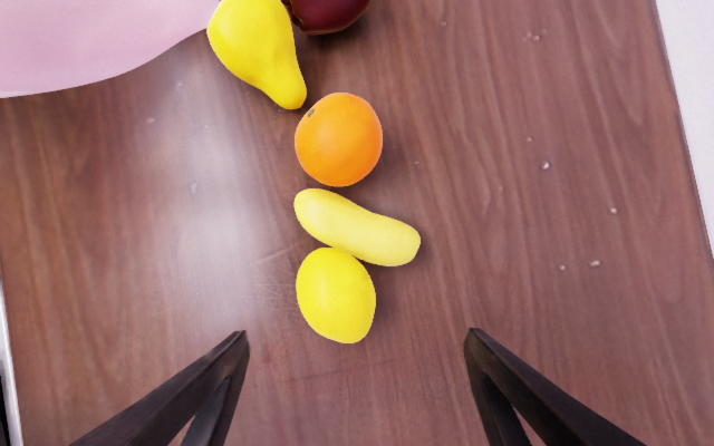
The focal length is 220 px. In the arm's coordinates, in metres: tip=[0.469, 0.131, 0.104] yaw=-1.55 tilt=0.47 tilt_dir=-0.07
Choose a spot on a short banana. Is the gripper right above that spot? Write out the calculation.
Short banana: pixel (330, 222)
Spot straight below the gripper: (352, 293)
Gap right in the picture ≈ -0.017 m
Gap up in the picture ≈ 0.052 m
Picture right, in the arm's axes = (cos(yaw), sin(yaw)) = (cos(-1.55), sin(-1.55)) = (0.021, -1.000)
Picture up, in the arm's axes = (-sin(yaw), cos(yaw)) = (1.000, 0.021)
Move = gap right × picture right + gap up × picture up = -0.017 × (0.021, -1.000) + 0.052 × (1.000, 0.021) = (0.052, 0.018) m
New position = tip + move = (0.469, 0.131) + (0.052, 0.018) = (0.521, 0.149) m
Distance to move = √(0.052² + 0.018²) = 0.055 m
Lined up (within 0.02 m)? 0.055 ≥ 0.02, so no
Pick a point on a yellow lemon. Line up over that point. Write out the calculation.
Yellow lemon: pixel (330, 298)
Spot straight below the gripper: (352, 293)
Gap right in the picture ≈ -0.015 m
Gap up in the picture ≈ -0.003 m
Picture right, in the arm's axes = (cos(yaw), sin(yaw)) = (cos(-1.55), sin(-1.55)) = (0.021, -1.000)
Picture up, in the arm's axes = (-sin(yaw), cos(yaw)) = (1.000, 0.021)
Move = gap right × picture right + gap up × picture up = -0.015 × (0.021, -1.000) + (-0.003) × (1.000, 0.021) = (-0.003, 0.015) m
New position = tip + move = (0.469, 0.131) + (-0.003, 0.015) = (0.466, 0.146) m
Distance to move = √((-0.003)² + 0.015²) = 0.015 m
Lined up already (within 0.02 m)? 0.015 < 0.02, so yes
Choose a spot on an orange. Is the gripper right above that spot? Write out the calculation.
Orange: pixel (351, 132)
Spot straight below the gripper: (352, 293)
Gap right in the picture ≈ 0.001 m
Gap up in the picture ≈ 0.112 m
Picture right, in the arm's axes = (cos(yaw), sin(yaw)) = (cos(-1.55), sin(-1.55)) = (0.021, -1.000)
Picture up, in the arm's axes = (-sin(yaw), cos(yaw)) = (1.000, 0.021)
Move = gap right × picture right + gap up × picture up = 0.001 × (0.021, -1.000) + 0.112 × (1.000, 0.021) = (0.112, 0.001) m
New position = tip + move = (0.469, 0.131) + (0.112, 0.001) = (0.581, 0.132) m
Distance to move = √(0.112² + 0.001²) = 0.112 m
Lined up (within 0.02 m)? 0.112 ≥ 0.02, so no
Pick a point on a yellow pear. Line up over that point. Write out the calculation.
Yellow pear: pixel (253, 34)
Spot straight below the gripper: (352, 293)
Gap right in the picture ≈ -0.070 m
Gap up in the picture ≈ 0.191 m
Picture right, in the arm's axes = (cos(yaw), sin(yaw)) = (cos(-1.55), sin(-1.55)) = (0.021, -1.000)
Picture up, in the arm's axes = (-sin(yaw), cos(yaw)) = (1.000, 0.021)
Move = gap right × picture right + gap up × picture up = -0.070 × (0.021, -1.000) + 0.191 × (1.000, 0.021) = (0.190, 0.074) m
New position = tip + move = (0.469, 0.131) + (0.190, 0.074) = (0.659, 0.205) m
Distance to move = √(0.190² + 0.074²) = 0.204 m
Lined up already (within 0.02 m)? 0.204 ≥ 0.02, so no
